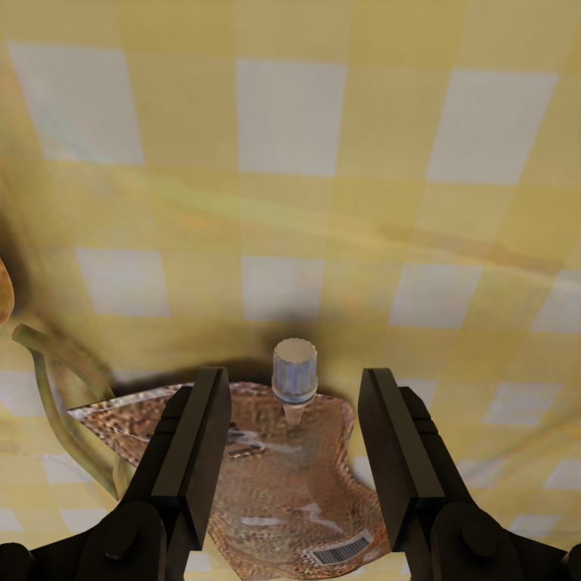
Going 0.53 inches along the direction the fingers point: short of the surface at <456, 344> still? Reply YES or NO.
YES

what's the side-to-side gap from the fingers to the surface at <545, 76>
2.5 inches right

What lateral offset separates the surface at <159, 34> from the gripper's fingertips?
1.3 inches left

How far is it, along the gripper's heading, from the fingertips to the surface at <159, 34>?
1.2 inches

What is the depth value of the surface at <545, 76>?
3.1 inches

To center the gripper on the surface at <456, 344>, go left or right?
right

